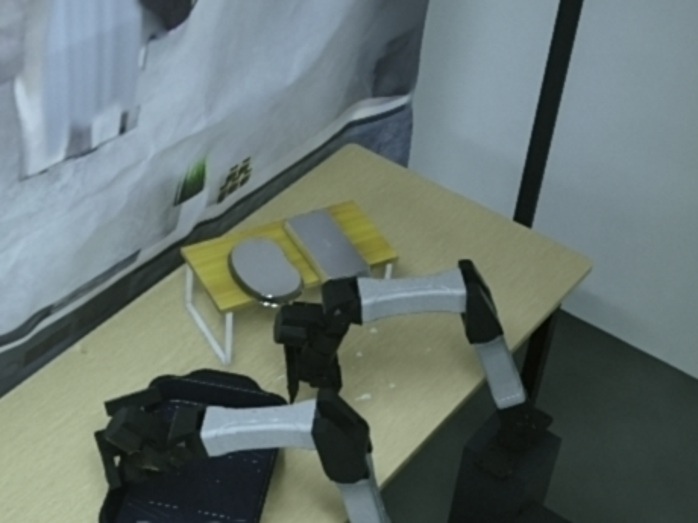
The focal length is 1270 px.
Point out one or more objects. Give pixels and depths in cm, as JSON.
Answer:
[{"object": "silver kidney-shaped tray", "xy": [279, 282], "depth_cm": 251.5}, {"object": "wooden stand", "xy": [211, 276], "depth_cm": 254.4}]

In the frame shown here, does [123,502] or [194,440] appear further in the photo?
[123,502]

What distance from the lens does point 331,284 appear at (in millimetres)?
2186

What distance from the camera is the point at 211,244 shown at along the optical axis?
261.6 cm

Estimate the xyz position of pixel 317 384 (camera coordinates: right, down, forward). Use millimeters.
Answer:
(-56, 220, 2277)

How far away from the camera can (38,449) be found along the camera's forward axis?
238.9cm

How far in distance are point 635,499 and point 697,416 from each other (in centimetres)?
38.0

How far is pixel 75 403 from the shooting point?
8.140 feet

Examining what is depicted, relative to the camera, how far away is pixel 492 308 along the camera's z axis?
2.20 meters

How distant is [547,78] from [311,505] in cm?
157.0

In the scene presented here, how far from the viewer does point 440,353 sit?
8.749ft

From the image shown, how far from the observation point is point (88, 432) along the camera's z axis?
2.43 meters

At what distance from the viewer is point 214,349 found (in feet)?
8.60

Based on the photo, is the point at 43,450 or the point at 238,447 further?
the point at 43,450

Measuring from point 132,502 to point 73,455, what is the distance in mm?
162

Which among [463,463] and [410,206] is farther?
[410,206]

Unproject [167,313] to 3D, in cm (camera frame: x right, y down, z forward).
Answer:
(-38.6, 11.0, 269.2)

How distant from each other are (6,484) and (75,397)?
24.0cm
